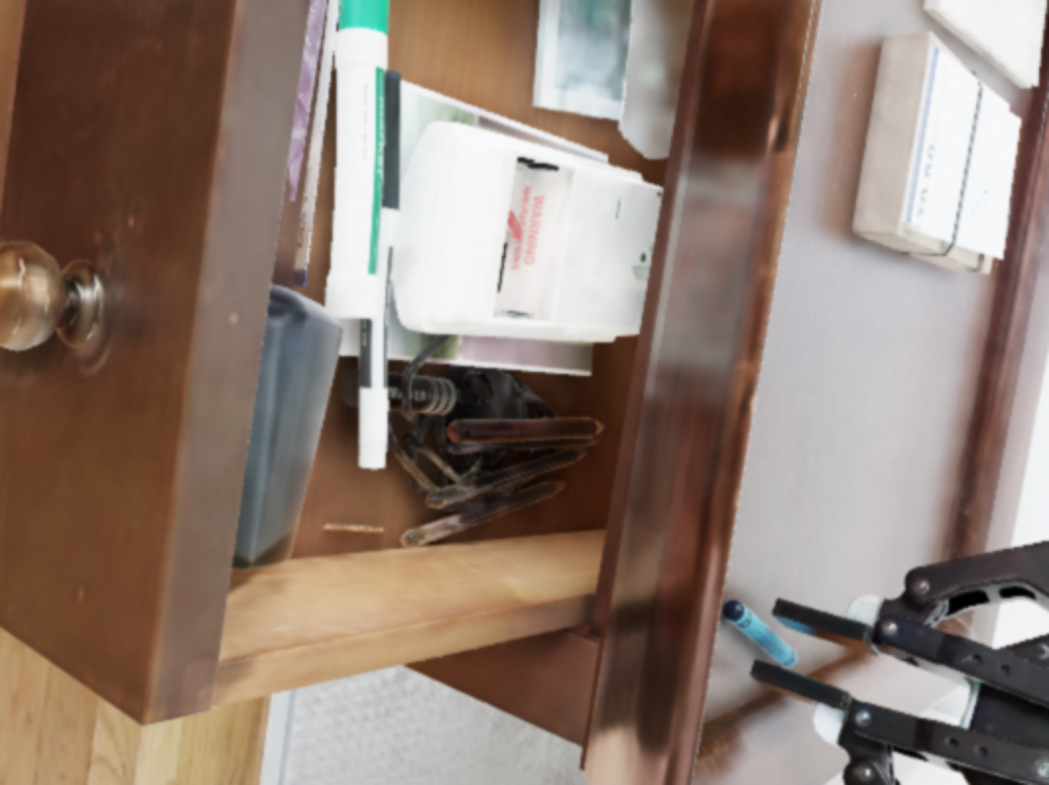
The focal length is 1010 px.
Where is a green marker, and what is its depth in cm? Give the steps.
Position in the image: (359, 75)
Endpoints: (351, 318), (362, 27)
Size in the image = √((362 − 351)² + (318 − 27)²) = 291 px
Real size ≈ 9.3 cm
Depth = focal length × real size / size in the image = 1010 × 9.3 / 291 = 32.3 cm
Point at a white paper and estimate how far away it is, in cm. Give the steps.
Position in the image: (931, 203)
Endpoints: (926, 233), (955, 61)
Size in the image = √((955 − 926)² + (233 − 61)²) = 174 px
Real size ≈ 7.1 cm
Depth = focal length × real size / size in the image = 1010 × 7.1 / 174 = 41.2 cm
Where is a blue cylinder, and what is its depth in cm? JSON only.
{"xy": [735, 608], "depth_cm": 37.7}
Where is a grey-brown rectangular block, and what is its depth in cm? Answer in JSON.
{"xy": [886, 113], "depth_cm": 40.7}
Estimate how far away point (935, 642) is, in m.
0.356
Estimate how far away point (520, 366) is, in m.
0.415
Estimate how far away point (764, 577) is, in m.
0.409
